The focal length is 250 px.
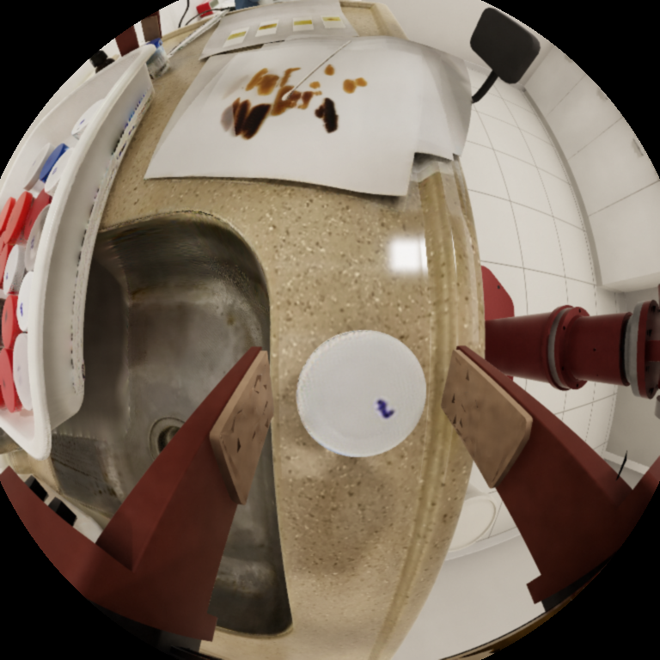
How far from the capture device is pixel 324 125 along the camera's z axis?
0.430 ft

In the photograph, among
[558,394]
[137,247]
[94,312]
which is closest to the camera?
[137,247]

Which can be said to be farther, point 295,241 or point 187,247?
point 187,247

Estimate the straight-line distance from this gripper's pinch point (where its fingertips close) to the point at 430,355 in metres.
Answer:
0.070

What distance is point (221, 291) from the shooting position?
231mm

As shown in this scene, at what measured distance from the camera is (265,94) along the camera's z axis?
13.4cm

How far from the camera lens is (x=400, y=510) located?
0.126 m

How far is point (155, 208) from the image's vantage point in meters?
0.133

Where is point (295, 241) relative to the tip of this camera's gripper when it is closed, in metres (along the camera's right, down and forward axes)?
(-0.030, -0.065, 0.055)

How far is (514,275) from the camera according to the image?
0.994 m

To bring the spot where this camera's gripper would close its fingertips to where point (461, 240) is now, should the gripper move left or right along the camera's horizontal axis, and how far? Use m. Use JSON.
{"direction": "right", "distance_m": 0.063}

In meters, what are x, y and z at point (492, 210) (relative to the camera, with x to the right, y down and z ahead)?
(0.849, -0.625, 1.007)

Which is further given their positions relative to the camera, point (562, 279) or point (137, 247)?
point (562, 279)

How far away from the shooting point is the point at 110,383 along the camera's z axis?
234 mm

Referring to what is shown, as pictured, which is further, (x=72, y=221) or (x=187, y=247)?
(x=187, y=247)

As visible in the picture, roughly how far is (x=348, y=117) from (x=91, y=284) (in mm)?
327

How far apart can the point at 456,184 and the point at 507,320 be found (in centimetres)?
43.4

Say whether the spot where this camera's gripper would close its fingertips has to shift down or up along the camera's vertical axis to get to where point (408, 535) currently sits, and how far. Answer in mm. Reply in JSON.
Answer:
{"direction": "down", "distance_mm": 125}

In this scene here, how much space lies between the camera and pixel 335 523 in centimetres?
12.6

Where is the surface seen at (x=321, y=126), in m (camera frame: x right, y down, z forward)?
(-0.006, -0.138, 0.131)

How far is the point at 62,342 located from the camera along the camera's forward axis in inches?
3.92

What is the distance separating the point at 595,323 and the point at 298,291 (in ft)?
1.294

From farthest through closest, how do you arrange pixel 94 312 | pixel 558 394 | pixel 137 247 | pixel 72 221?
pixel 558 394
pixel 94 312
pixel 137 247
pixel 72 221

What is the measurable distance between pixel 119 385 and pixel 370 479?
316 mm

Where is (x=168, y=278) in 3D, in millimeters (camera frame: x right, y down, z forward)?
(-170, -54, 220)

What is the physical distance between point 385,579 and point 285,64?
1.482 ft

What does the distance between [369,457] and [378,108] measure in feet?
0.758
